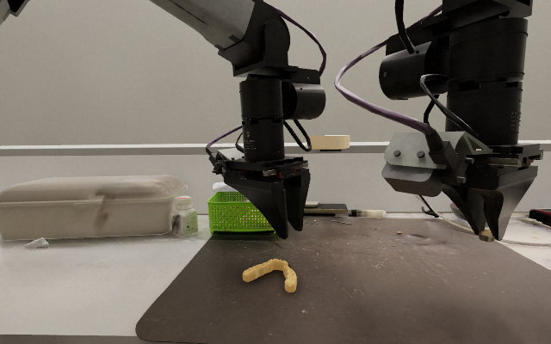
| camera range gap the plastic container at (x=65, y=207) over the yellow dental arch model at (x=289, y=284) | 17.8 cm |
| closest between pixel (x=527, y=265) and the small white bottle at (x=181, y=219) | pixel (x=527, y=265) |
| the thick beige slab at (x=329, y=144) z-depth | 50.9 cm |
